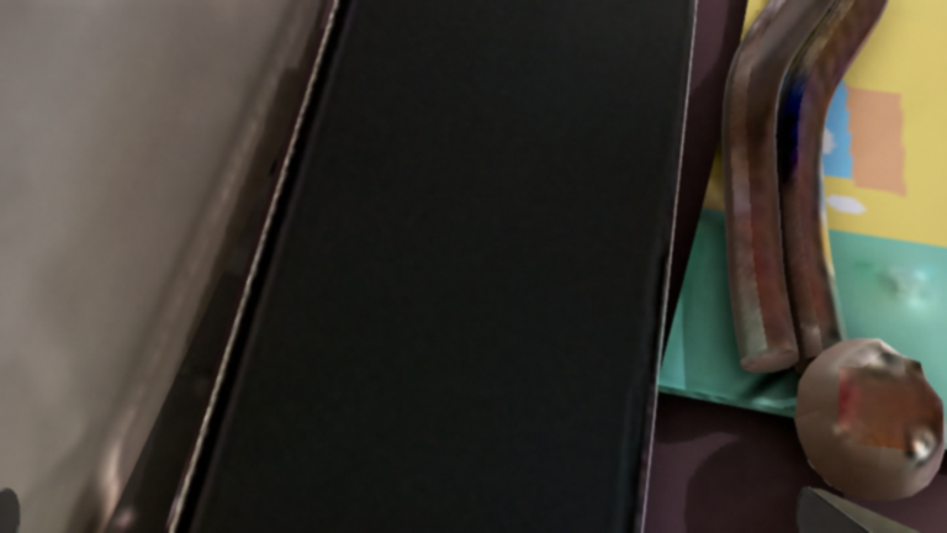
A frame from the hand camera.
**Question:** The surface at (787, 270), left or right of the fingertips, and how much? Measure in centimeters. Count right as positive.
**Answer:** 6.0

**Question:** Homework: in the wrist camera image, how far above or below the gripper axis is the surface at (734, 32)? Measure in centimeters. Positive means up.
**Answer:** 5.3

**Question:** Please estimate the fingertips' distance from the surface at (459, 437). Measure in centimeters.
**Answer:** 3.3

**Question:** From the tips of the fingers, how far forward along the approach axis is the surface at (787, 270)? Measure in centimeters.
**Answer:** 5.2

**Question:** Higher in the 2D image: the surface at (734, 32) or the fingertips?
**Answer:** the surface at (734, 32)

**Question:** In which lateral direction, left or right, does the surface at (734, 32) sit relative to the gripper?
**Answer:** right

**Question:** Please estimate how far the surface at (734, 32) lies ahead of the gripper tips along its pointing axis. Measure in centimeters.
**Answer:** 10.5

